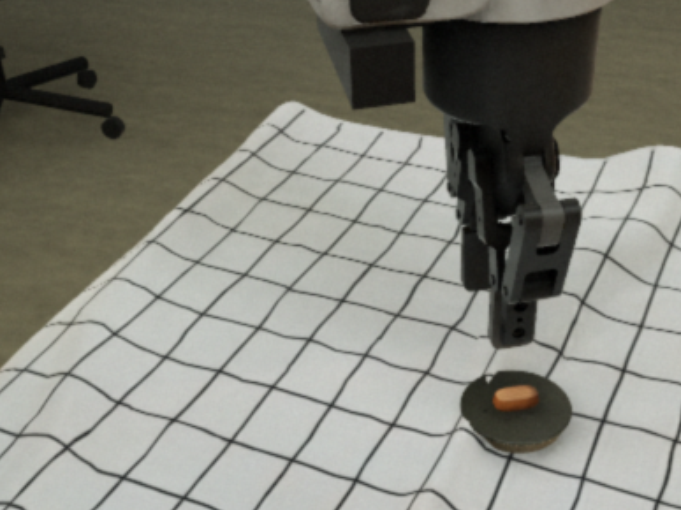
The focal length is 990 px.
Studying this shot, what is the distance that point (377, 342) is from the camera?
0.611 meters

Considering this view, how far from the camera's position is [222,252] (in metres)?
0.703

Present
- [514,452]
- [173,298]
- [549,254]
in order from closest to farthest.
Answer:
[549,254], [514,452], [173,298]

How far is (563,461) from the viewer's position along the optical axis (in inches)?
20.42

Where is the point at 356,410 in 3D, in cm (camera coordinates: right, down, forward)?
(0.9, 8.9, 55.9)

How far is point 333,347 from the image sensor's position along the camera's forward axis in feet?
1.995

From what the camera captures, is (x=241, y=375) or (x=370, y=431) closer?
(x=370, y=431)

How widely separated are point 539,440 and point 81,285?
1630mm

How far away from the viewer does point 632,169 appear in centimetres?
74.3

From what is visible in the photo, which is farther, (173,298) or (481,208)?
(173,298)

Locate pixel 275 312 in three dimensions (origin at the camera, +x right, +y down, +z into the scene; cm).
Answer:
(-4.2, 3.7, 64.2)

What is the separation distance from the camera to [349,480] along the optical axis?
51.4cm

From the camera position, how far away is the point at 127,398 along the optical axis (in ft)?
1.891

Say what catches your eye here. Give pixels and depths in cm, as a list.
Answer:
- small dark green lid (511, 396): 53.3 cm

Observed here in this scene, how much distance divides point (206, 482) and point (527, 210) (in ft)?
0.753

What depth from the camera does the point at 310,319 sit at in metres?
0.634

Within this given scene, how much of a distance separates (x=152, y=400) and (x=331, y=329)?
121 millimetres

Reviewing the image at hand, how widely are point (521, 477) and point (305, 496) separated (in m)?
0.113
